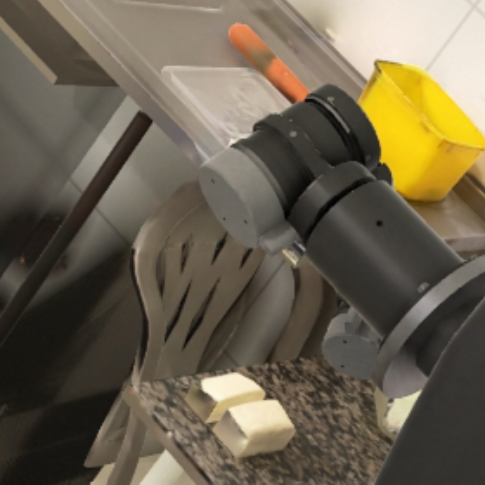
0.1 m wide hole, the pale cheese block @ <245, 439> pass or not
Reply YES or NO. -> YES.
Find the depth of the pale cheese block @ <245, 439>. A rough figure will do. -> 2.3 m.
